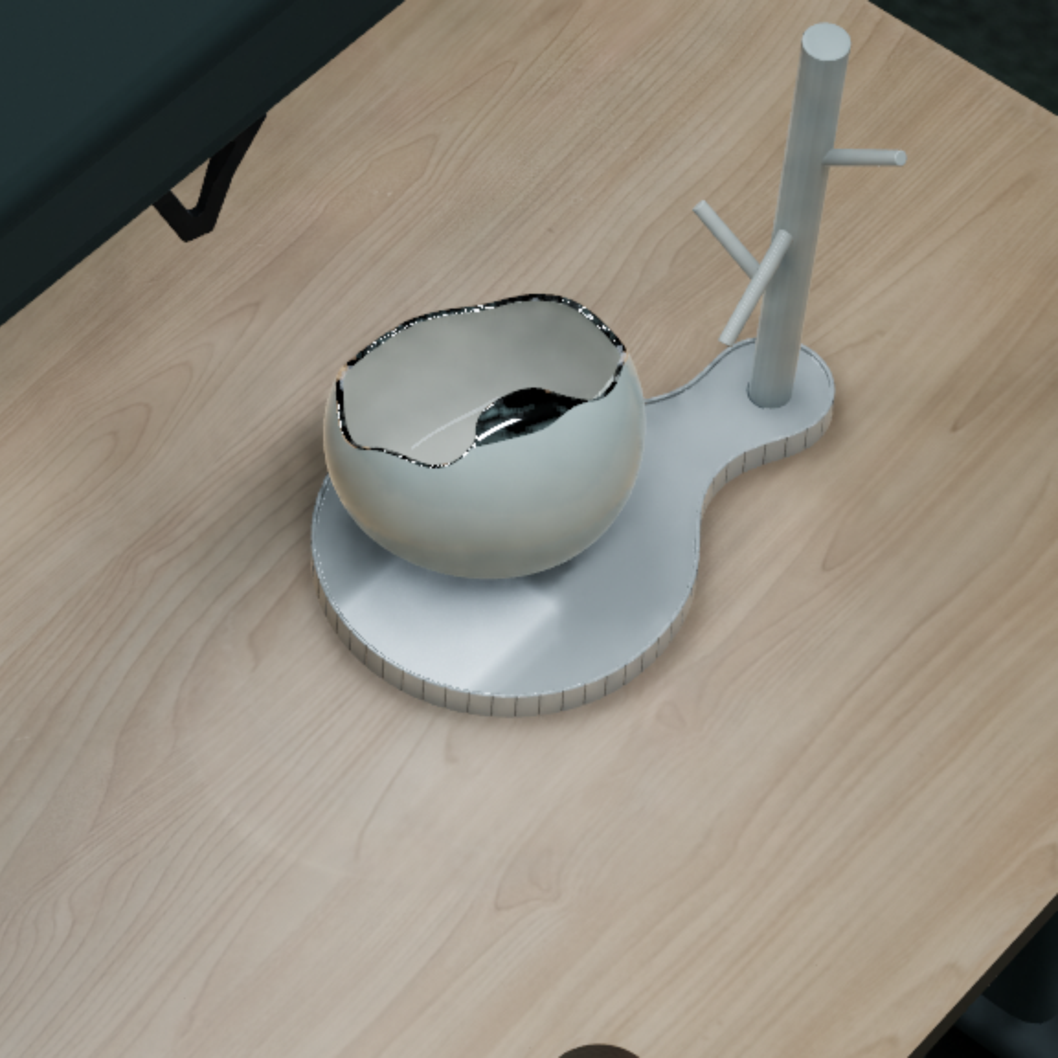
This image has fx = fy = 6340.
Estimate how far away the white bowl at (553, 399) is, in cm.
267.8
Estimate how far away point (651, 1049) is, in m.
2.612
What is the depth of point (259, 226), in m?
2.870
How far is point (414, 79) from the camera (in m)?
2.920
